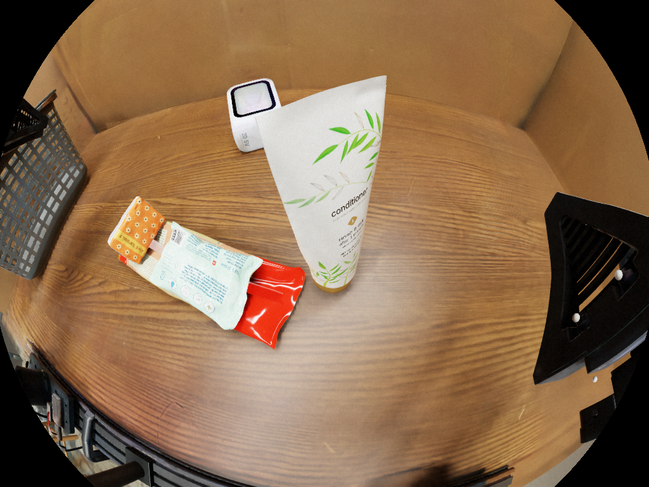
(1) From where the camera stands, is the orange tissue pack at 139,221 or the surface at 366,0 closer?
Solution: orange tissue pack at 139,221
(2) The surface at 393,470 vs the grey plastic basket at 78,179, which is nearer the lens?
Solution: surface at 393,470
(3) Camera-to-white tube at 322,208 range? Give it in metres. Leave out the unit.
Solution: 0.124
